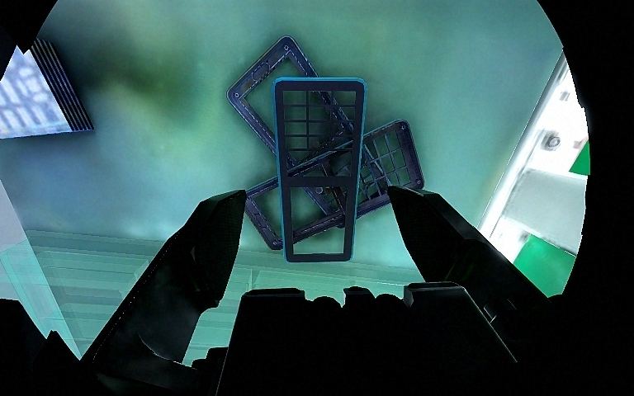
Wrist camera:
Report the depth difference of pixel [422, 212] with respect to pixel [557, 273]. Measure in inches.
-5.5 inches
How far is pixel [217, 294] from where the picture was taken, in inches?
2.8 inches
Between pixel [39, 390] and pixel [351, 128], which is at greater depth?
Pixel [351, 128]
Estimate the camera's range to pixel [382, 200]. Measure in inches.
6.3 inches
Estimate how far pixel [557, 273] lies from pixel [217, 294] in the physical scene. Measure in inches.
13.1 inches
